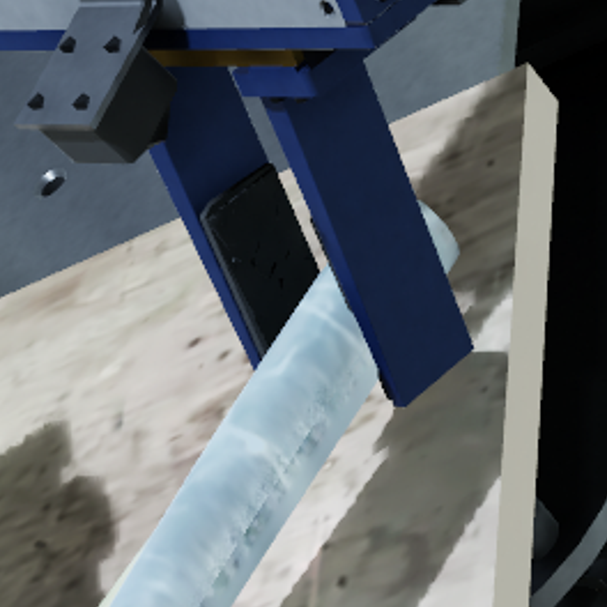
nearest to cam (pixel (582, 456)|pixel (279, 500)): Pixel (279, 500)
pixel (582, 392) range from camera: 1.67 meters
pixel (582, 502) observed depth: 1.63 meters
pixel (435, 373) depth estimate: 1.31 meters
